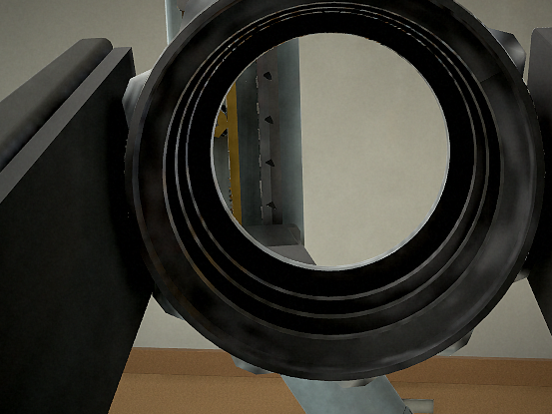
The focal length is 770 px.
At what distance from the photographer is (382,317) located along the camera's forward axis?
0.291 feet

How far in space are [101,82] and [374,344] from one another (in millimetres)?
39

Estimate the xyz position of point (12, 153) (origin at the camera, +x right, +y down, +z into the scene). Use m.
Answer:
(-0.021, -0.004, 0.060)

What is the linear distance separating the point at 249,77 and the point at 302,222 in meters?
0.06

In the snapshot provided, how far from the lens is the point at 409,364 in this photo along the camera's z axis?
78mm

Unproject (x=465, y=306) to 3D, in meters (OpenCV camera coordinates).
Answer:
(0.020, 0.010, 0.080)

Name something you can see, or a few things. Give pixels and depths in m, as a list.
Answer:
- black hose end cuff (486, 206): 0.086 m

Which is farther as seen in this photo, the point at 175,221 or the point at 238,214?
the point at 238,214

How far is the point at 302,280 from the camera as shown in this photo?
0.10 meters

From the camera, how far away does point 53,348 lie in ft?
0.20

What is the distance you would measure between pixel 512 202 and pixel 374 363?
0.072 ft

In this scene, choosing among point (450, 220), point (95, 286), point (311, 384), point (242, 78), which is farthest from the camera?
point (311, 384)

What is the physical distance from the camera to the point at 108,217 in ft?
0.25

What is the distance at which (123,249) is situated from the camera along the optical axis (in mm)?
82

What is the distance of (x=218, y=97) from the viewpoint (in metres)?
0.10

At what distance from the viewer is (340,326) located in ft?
0.29

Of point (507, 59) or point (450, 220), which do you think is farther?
point (450, 220)

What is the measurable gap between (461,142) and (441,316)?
0.088 ft
